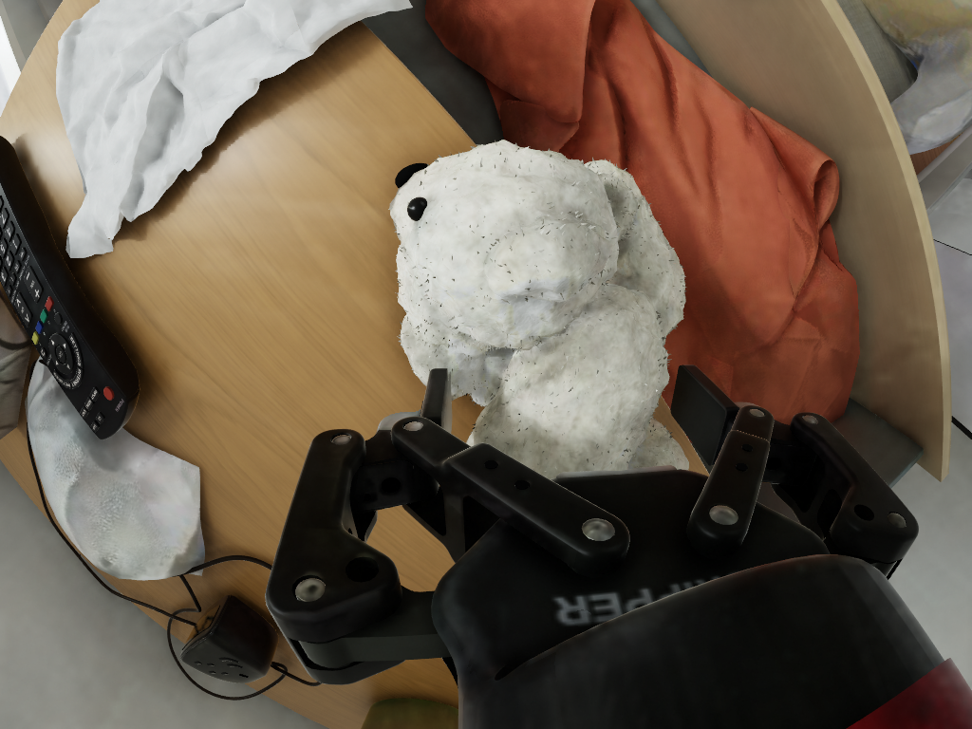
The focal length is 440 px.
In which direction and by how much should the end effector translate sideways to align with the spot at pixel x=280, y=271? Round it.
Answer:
0.12 metres left.
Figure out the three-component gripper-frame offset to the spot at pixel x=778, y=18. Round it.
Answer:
0.18 metres right / 0.22 metres up / 0.12 metres forward.
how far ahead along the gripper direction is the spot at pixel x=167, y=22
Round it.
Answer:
0.02 metres.
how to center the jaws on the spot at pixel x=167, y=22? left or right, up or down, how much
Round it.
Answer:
0.17 metres left / 0.17 metres up.
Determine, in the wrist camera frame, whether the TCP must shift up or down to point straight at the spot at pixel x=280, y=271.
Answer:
Up.
